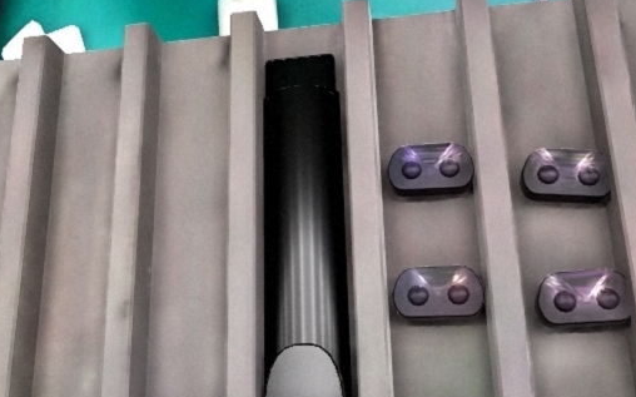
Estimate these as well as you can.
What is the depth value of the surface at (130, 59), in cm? 21 cm
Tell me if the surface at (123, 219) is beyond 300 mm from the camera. nope
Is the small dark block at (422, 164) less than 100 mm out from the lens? nope
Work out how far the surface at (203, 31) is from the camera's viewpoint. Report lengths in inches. 18 in
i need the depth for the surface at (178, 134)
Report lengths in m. 0.21 m
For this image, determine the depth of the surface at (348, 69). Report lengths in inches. 8 in
